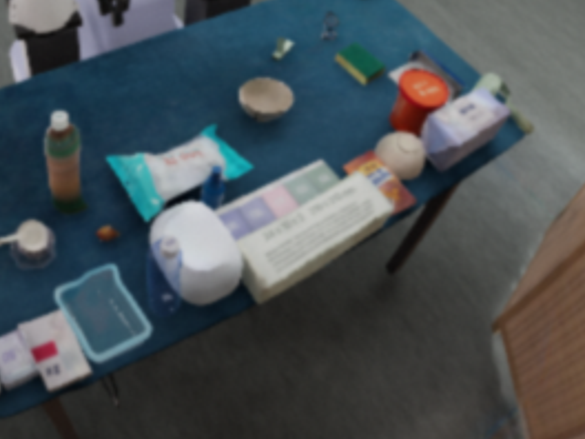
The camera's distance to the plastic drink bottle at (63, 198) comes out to 1.0 m.
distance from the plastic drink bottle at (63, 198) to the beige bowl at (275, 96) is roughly 0.5 m
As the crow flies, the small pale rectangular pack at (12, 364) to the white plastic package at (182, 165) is 0.5 m.
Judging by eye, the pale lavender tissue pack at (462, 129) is 1.2 m from the camera.
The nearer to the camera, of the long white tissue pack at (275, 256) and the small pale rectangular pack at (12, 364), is the small pale rectangular pack.
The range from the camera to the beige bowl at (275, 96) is 1.3 m.
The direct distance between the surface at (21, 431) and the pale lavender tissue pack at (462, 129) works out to 1.4 m.
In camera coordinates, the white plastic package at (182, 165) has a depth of 1.1 m.
